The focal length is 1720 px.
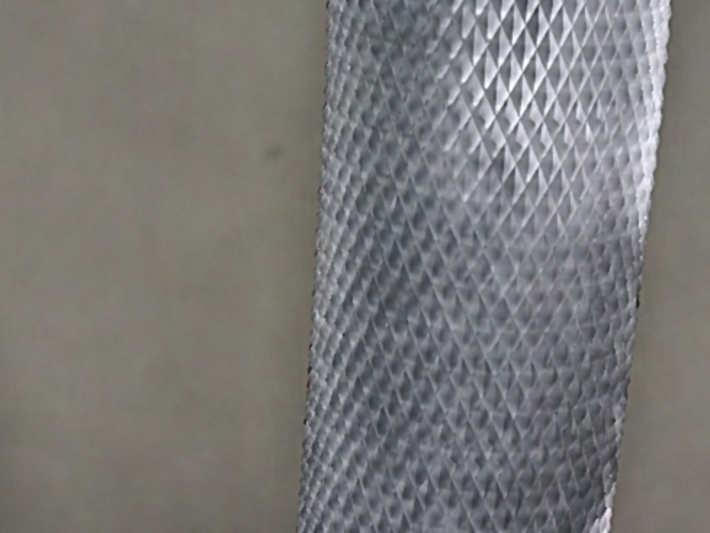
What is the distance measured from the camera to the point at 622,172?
122 mm

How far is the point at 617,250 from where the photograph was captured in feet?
0.41

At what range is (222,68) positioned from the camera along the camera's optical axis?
0.18 m

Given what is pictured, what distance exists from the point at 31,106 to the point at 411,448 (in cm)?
7.4

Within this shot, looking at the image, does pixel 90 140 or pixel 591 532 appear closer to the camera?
pixel 591 532

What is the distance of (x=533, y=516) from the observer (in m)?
0.13

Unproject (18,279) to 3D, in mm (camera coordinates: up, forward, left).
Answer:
(-1, 188, 36)

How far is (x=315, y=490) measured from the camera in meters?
0.13

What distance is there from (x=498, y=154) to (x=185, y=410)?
8.1 centimetres

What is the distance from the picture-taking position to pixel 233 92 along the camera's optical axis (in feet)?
0.59

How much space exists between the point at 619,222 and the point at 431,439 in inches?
0.82

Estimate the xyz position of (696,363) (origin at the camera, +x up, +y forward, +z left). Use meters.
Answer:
(-0.010, 0.184, -0.037)

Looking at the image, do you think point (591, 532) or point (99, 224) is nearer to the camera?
point (591, 532)

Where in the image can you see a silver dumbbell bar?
[542, 15]

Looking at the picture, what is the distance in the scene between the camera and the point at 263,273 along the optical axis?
0.18 m

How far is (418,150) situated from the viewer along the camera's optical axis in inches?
4.71
